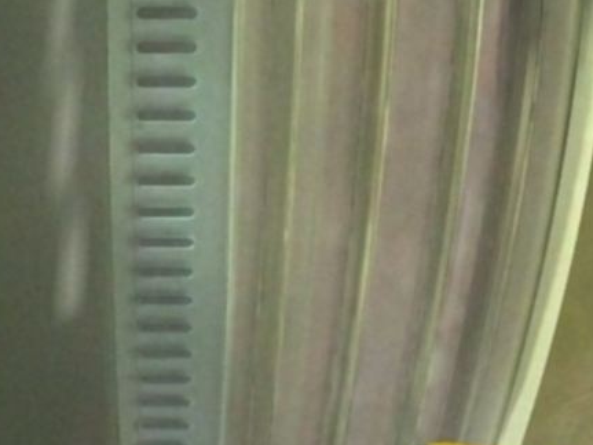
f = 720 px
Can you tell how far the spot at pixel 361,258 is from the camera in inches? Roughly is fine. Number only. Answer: 10
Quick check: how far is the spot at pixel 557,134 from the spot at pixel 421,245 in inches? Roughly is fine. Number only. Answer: 3
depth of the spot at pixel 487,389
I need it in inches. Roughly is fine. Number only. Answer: 12
